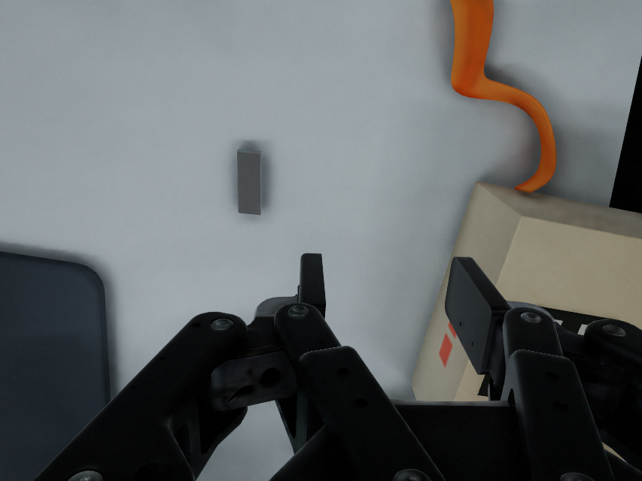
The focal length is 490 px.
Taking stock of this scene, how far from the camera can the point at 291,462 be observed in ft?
0.273

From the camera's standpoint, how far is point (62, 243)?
26.9 cm

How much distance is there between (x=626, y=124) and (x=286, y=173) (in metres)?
0.182

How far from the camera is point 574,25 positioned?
24.1 cm

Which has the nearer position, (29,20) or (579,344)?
(579,344)

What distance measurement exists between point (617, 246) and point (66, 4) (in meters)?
0.274

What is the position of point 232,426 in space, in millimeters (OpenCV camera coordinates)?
(-21, 45, 119)

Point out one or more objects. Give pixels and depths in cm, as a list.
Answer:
- grey block (251, 191): 25.6 cm

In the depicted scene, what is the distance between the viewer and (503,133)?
0.849 feet

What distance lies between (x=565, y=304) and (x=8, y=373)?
1.005 ft

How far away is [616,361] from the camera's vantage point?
0.377 ft

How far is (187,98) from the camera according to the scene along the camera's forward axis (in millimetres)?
245

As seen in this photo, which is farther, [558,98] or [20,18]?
[558,98]

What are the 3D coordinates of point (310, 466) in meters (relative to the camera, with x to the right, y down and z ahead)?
(-0.002, 0.038, 0.081)

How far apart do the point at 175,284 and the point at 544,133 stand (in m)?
0.216

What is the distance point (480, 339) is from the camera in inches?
5.51

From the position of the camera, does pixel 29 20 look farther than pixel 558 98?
No

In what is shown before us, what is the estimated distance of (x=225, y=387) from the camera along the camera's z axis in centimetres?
11.6
